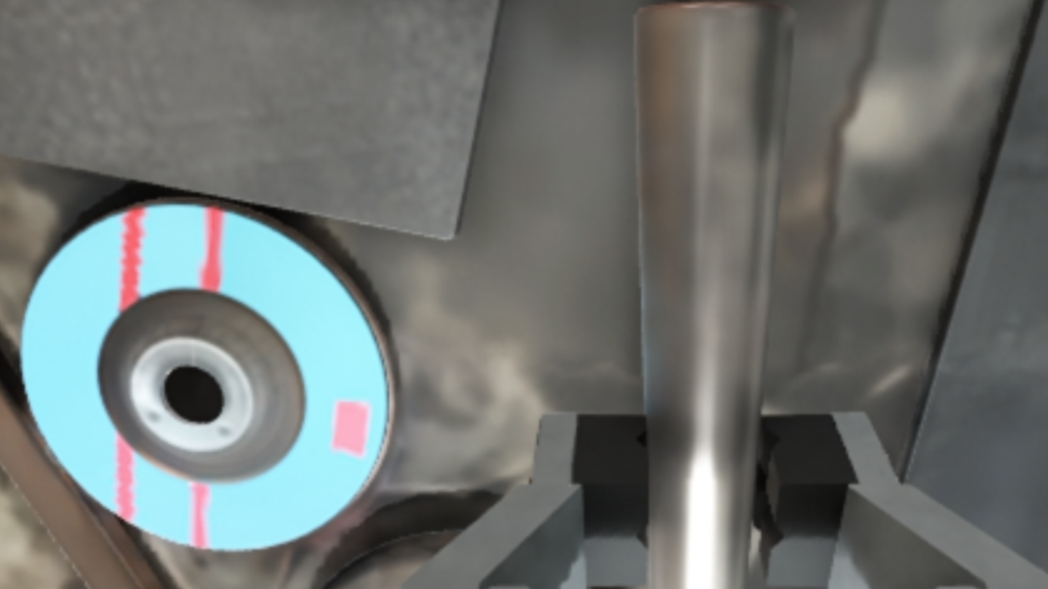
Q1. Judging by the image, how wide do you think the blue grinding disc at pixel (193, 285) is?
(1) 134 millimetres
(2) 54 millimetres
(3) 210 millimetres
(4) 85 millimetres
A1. (4)

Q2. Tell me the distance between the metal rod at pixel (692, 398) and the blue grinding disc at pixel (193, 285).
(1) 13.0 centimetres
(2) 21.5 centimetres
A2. (1)

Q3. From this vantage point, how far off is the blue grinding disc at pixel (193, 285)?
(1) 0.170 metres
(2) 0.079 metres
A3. (1)

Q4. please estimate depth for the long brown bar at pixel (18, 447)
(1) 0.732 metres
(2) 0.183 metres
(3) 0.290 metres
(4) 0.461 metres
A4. (2)

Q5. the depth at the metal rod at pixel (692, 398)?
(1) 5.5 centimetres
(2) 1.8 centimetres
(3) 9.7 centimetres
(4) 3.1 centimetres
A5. (3)

